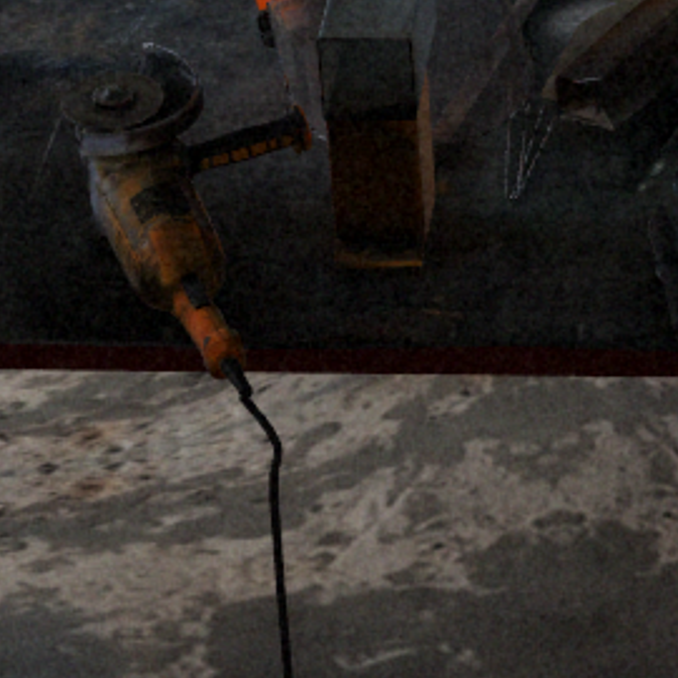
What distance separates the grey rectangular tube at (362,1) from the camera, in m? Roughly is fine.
4.2
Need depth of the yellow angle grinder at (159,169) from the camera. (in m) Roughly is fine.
4.4
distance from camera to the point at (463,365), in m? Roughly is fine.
4.2
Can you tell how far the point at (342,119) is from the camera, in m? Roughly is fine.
4.2
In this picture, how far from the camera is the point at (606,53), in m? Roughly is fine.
4.6
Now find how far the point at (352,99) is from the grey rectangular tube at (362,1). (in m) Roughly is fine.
0.1
